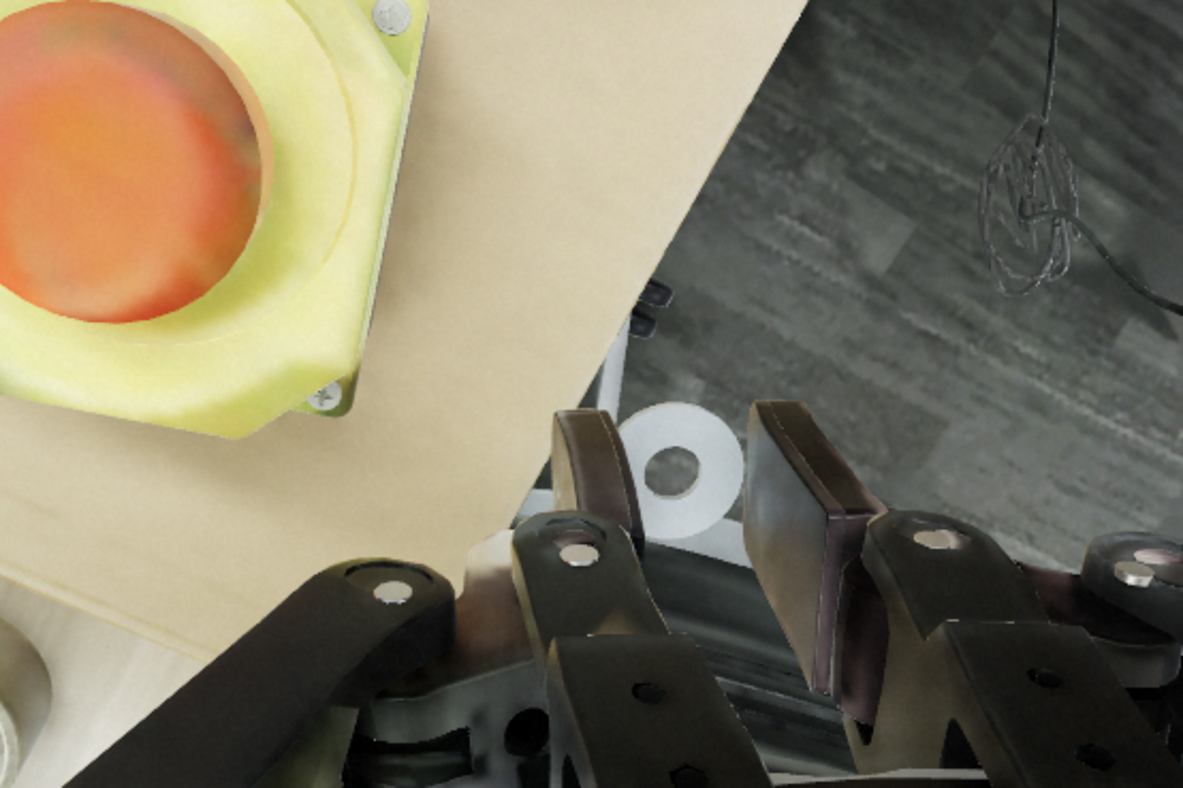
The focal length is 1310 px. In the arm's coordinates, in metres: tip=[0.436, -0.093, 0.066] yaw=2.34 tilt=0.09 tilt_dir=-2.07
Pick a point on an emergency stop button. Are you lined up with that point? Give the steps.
Emergency stop button: pixel (35, 184)
Spot straight below the gripper: (585, 303)
Error right in the image: about -0.081 m
Error up in the image: about 0.040 m
Image right, in the arm's axes = (cos(yaw), sin(yaw)) = (cos(2.34), sin(2.34)) = (-0.696, 0.718)
Image up, in the arm's axes = (-sin(yaw), cos(yaw)) = (-0.718, -0.696)
Move = error right * image right + error up * image up = -0.081 * (-0.696, 0.718) + 0.040 * (-0.718, -0.696) = (0.028, -0.086) m
Target = tip + move = (0.436, -0.093) + (0.028, -0.086) = (0.464, -0.179) m
Distance to move = sqrt(0.028^2 + (-0.086)^2) = 0.090 m
Lined up (within 0.02 m)? 0.090 >= 0.02, so no
